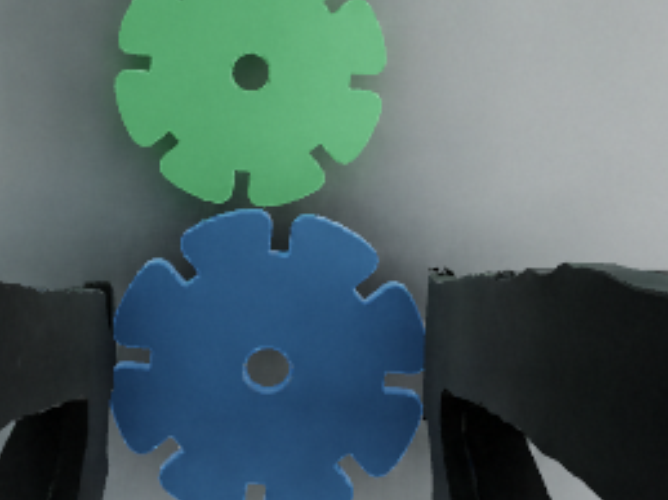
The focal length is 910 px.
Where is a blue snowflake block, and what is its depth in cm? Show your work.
Position in the image: (251, 442)
Opposite edges: (121, 361), (419, 372)
Apparent size = √((419 − 121)² + (372 − 361)²) = 298 px
Real size ≈ 3.1 cm
Depth = focal length × real size / apparent size = 910 × 3.1 / 298 = 9.5 cm
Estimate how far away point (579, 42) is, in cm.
11.3
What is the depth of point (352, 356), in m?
0.094
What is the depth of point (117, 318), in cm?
9.3
